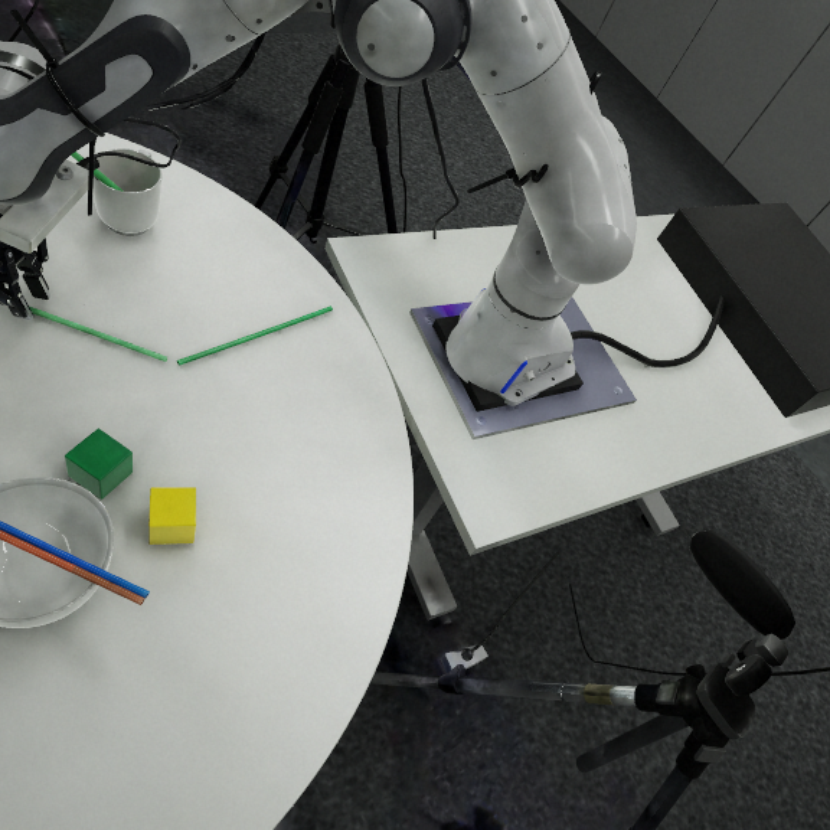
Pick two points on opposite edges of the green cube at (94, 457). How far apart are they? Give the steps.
Actual size: about 6.7 cm
Edges: (80, 441), (119, 484)
Size in pixels = sqrt((119 - 80)^2 + (484 - 441)^2) = 58 px
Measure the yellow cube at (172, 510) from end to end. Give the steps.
Actual size: about 6.6 cm
Edges: (172, 487), (172, 543)
Size in pixels = 543 - 487 = 56 px
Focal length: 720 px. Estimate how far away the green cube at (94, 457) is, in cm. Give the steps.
Depth = focal length * actual size / size in pixels = 720 * 6.7 / 58 = 83.2 cm
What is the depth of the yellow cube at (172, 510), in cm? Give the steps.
Depth = focal length * actual size / size in pixels = 720 * 6.6 / 56 = 84.9 cm
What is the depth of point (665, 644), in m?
1.856
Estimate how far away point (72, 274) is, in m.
0.995
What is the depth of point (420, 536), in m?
1.683
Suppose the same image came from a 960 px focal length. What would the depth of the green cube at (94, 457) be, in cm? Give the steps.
Depth = focal length * actual size / size in pixels = 960 * 6.7 / 58 = 110.9 cm
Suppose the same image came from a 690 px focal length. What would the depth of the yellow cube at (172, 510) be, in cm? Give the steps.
Depth = focal length * actual size / size in pixels = 690 * 6.6 / 56 = 81.3 cm
